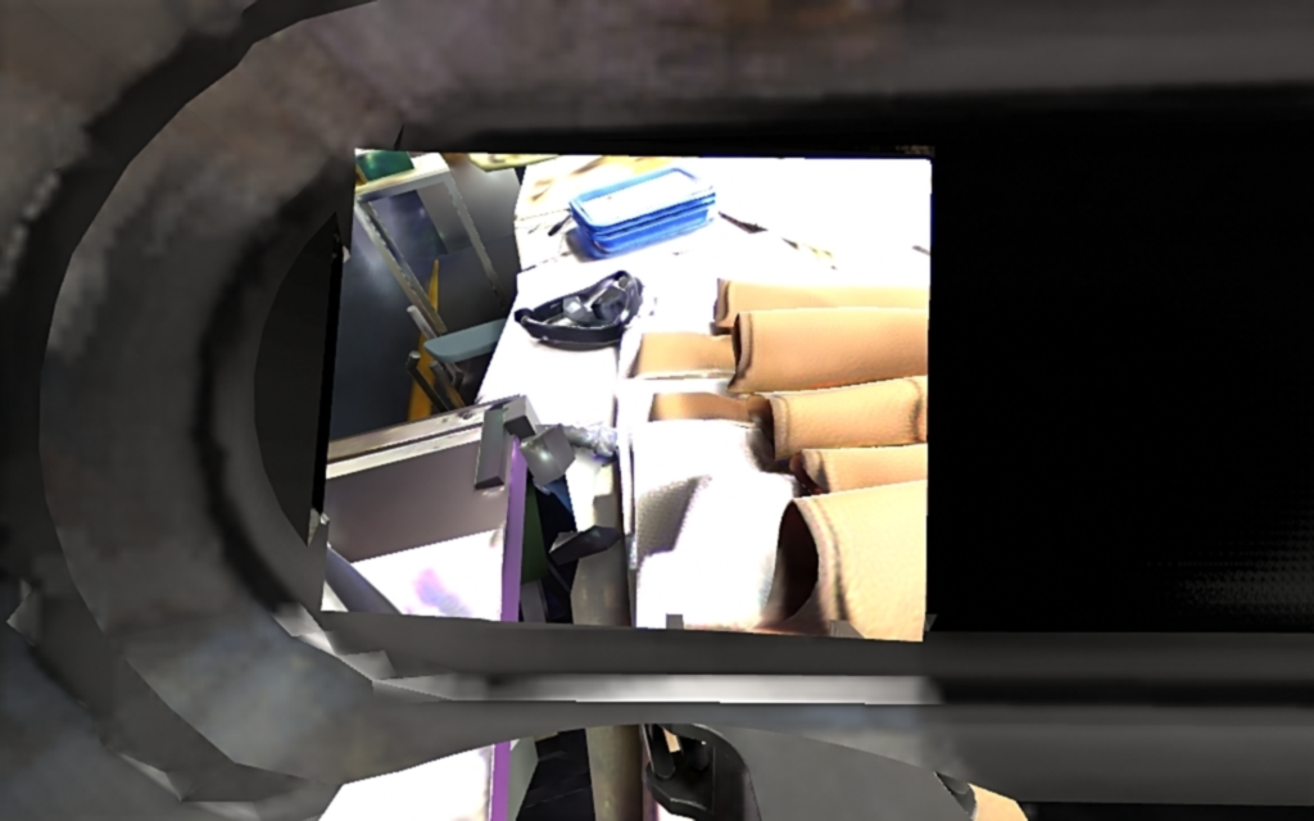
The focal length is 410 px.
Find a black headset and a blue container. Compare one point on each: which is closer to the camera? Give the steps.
Black headset: pixel (614, 317), depth ≈ 57.4 cm
Blue container: pixel (631, 234), depth ≈ 82.9 cm
Compare the depths: 57.4 < 82.9
Closer: black headset
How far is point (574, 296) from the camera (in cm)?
64.5
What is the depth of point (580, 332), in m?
0.562
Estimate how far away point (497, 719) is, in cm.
1.5
